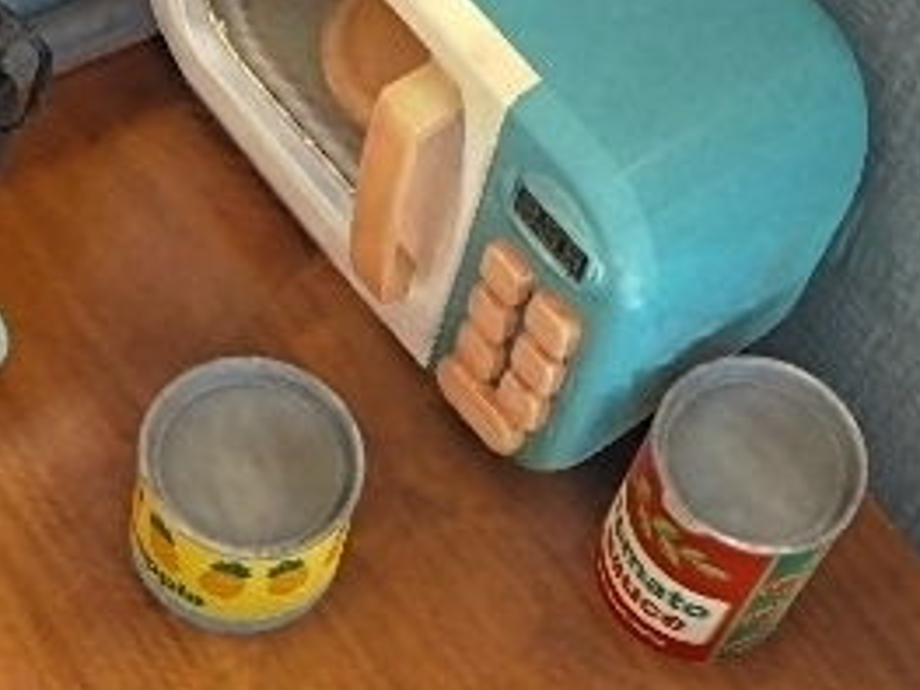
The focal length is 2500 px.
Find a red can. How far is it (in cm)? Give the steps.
Pixel: (757, 432)
Edge pixels: (637, 638), (812, 375)
Apparent span = sqrt((812 - 637)**2 + (638 - 375)**2) = 316 px
Physical span ~ 10.2 cm
Depth = focal length * physical span / apparent span = 2500 * 10.2 / 316 = 80.7 cm
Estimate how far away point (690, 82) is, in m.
0.70
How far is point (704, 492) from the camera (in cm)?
73.5
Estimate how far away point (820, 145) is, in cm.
71.9
